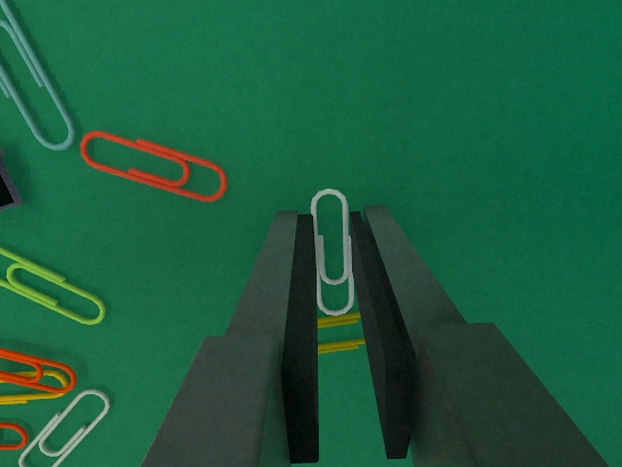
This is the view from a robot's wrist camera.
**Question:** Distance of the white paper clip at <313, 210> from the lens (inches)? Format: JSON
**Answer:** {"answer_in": 3.1}

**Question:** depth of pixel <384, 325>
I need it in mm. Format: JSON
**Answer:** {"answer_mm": 45}

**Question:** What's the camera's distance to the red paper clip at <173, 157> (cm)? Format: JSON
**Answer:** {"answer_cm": 7.5}

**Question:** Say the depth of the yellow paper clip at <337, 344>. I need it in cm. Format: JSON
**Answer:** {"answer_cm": 8.9}

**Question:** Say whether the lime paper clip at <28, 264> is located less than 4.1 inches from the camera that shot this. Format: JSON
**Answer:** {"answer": true}

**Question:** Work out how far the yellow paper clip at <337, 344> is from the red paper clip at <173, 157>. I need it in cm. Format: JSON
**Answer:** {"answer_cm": 5.1}

